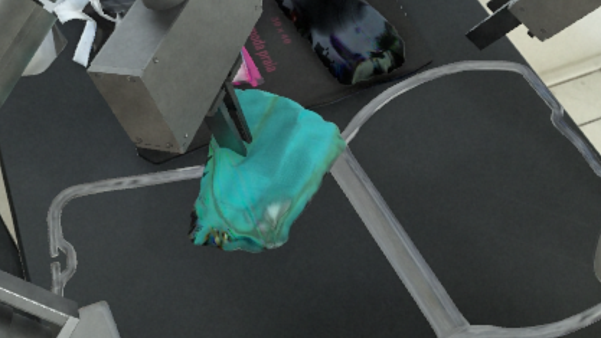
Q1. Camera-to-white label strip near (81, 55) range? Roughly is fine.
A1. 34 inches.

Q2. Compute the depth difference, the point at (257, 65) minus the turquoise folded garment near (286, 145). Roughly is fine.
A2. 10 inches.

Q3. How far from the camera would you say the glossy black garment near (340, 17) is? Roughly is fine.
A3. 35 inches.

